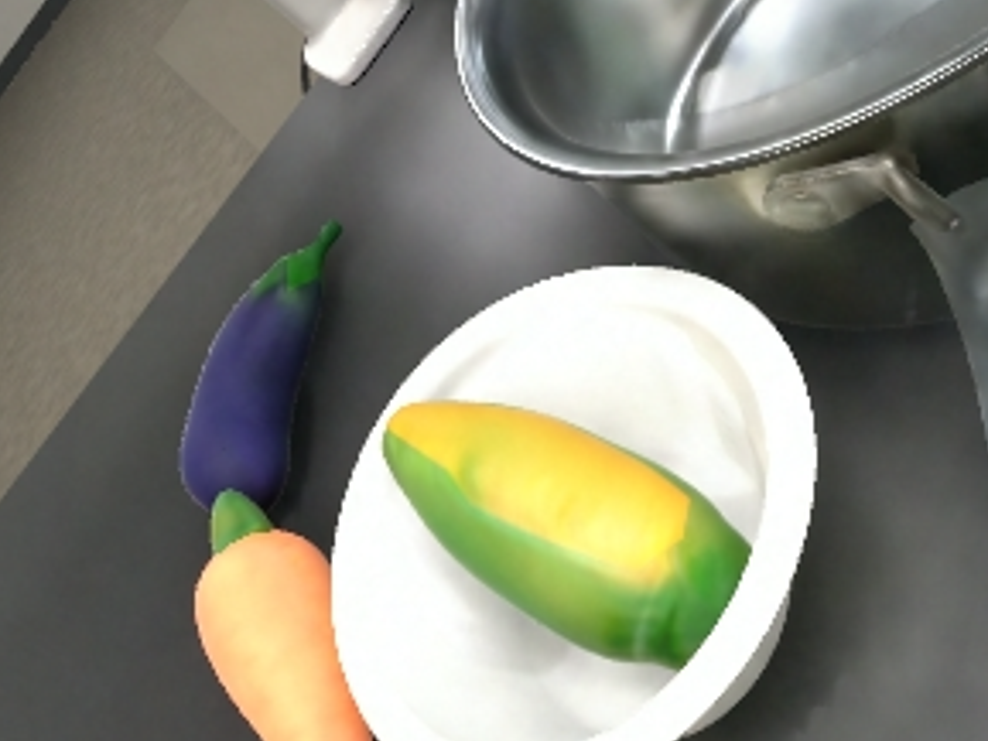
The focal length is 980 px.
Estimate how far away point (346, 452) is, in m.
0.33
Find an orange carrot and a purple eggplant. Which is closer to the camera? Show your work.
Orange carrot: at (258, 565), depth ~ 27.3 cm
Purple eggplant: at (288, 309), depth ~ 36.3 cm
Comparison: 27.3 < 36.3
Closer: orange carrot
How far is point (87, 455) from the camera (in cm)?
46.4
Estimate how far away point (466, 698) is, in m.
0.21
